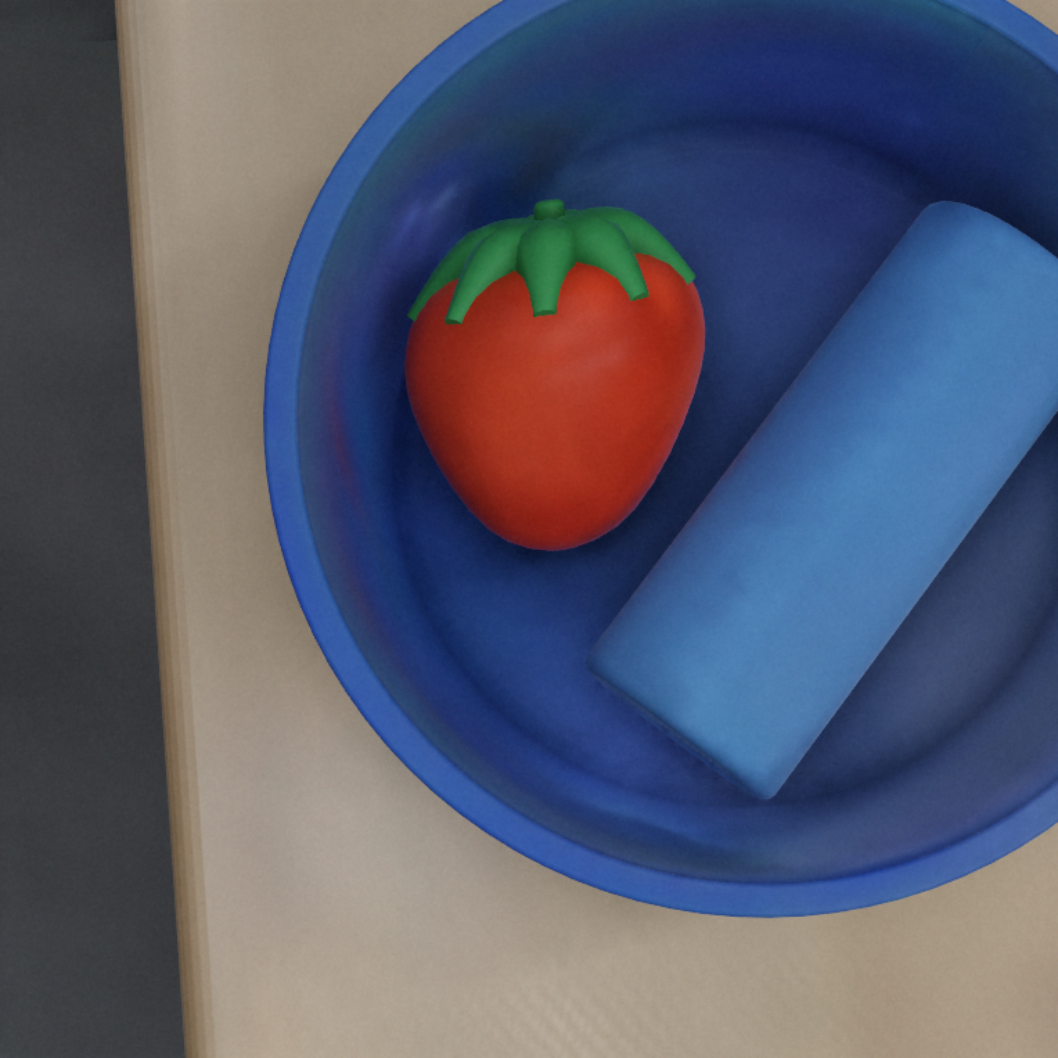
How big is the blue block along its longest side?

77mm

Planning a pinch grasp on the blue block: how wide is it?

30mm

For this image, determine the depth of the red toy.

294mm

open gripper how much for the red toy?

38mm

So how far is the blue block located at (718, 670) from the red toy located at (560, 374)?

41mm

